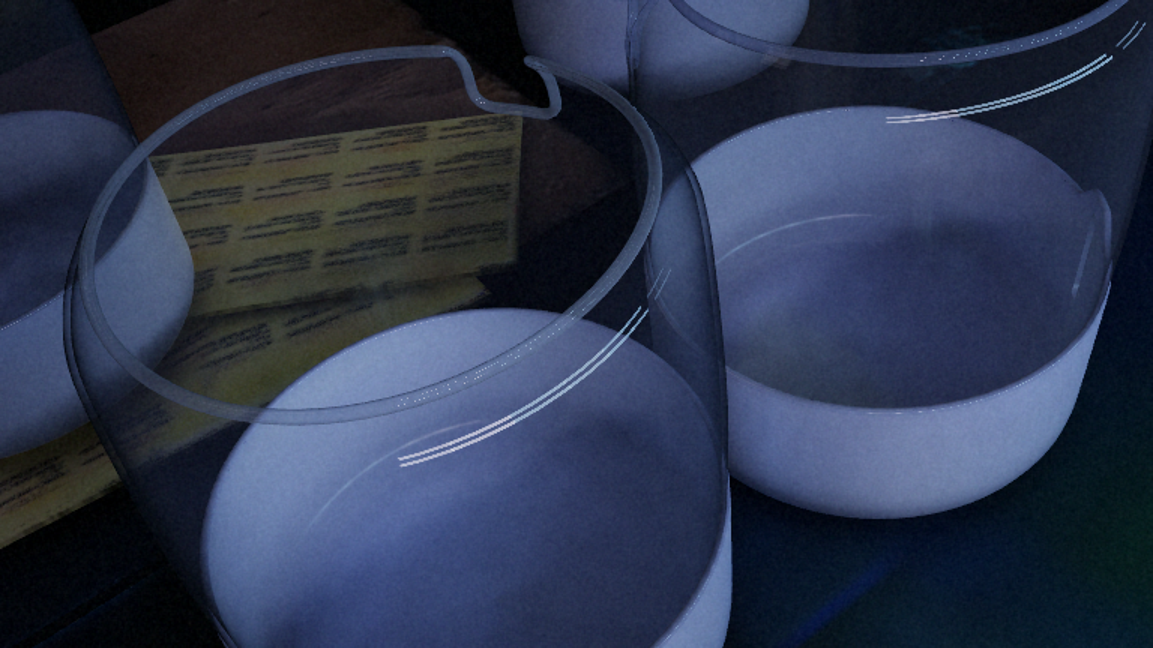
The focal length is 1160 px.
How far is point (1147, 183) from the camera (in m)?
0.561
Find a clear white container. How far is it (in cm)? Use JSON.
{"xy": [455, 317], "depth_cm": 44.6}
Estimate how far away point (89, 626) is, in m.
0.453
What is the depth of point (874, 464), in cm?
40.7
